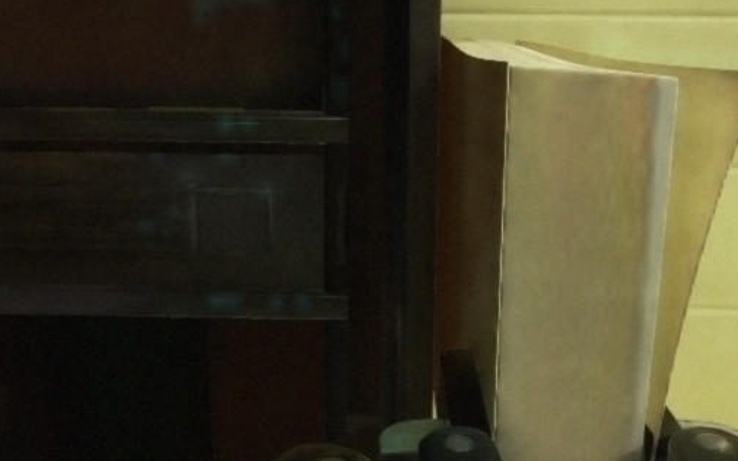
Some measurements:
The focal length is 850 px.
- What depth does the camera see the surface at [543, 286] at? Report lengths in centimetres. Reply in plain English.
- Looks like 12.4 centimetres.
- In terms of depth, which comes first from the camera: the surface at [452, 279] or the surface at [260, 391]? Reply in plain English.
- Closer: the surface at [452, 279]
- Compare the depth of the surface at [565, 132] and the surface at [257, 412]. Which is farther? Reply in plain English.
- The surface at [257, 412] sits farther back.
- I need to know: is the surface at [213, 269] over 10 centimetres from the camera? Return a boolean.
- True
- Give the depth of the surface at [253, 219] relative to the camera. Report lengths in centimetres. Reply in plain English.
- That's 20.7 centimetres.
